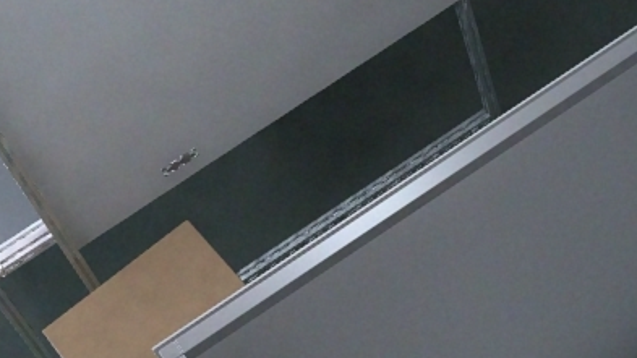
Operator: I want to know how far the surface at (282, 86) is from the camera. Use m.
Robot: 4.40
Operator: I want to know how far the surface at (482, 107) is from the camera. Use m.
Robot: 5.21
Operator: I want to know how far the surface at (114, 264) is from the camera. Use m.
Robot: 5.21
